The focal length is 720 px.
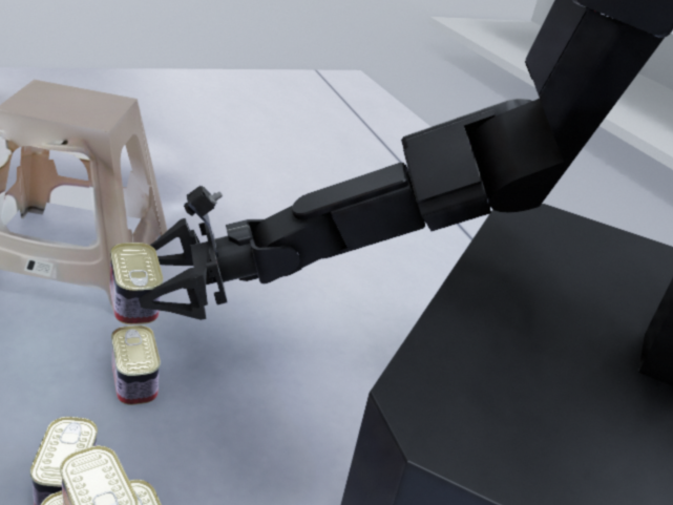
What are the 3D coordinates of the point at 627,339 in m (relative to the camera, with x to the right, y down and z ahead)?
(0.330, 0.099, 0.834)

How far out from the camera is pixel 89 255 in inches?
41.66

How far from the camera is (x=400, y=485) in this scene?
2.089ft

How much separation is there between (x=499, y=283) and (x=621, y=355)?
16.0 centimetres

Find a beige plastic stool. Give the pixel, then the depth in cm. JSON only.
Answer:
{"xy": [49, 114], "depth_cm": 101.2}

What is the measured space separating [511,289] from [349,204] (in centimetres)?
22.2

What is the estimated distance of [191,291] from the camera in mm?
857

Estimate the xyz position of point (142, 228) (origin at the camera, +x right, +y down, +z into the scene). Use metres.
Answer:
(-0.315, -0.039, 1.160)

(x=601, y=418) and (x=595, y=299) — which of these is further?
(x=595, y=299)

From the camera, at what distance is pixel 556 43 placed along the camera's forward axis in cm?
64.6

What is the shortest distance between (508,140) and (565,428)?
0.324 meters

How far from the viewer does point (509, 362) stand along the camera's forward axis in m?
0.762

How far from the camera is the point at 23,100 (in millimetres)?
1043

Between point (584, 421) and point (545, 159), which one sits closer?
point (584, 421)

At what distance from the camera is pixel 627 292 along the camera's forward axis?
3.029ft

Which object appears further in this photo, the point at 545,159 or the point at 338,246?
the point at 338,246

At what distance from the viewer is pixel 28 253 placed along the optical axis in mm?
1061

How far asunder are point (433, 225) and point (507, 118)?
0.499 feet
